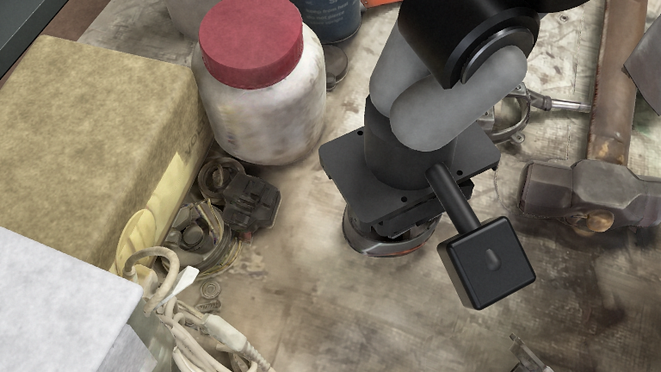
I'd like to know the distance between the hammer at (616, 192) and the white plastic container at (249, 133).
[A] 42.3cm [B] 28.1cm
Answer: [B] 28.1cm
Estimate depth: the white plastic container at (249, 133).
[A] 50.4cm [B] 25.3cm [C] 12.7cm
Answer: [A] 50.4cm
Along the viewing direction, how far away is point (96, 232)?
[A] 81.9cm [B] 40.2cm [C] 57.3cm
Answer: [B] 40.2cm
In this image, which is closer: point (413, 214) or the hammer at (616, 192)?
[A] the hammer at (616, 192) [B] point (413, 214)
Answer: [B] point (413, 214)
Which of these two is further from the camera: point (430, 172), point (183, 271)?
[A] point (183, 271) [B] point (430, 172)
Answer: [B] point (430, 172)
How far does point (72, 46) lie from the point of view of this shot?
[A] 24.5cm [B] 48.1cm
Answer: [B] 48.1cm
Please report the distance between the lens and point (310, 146).
[A] 30.5cm [B] 98.5cm [C] 54.8cm
Answer: [C] 54.8cm
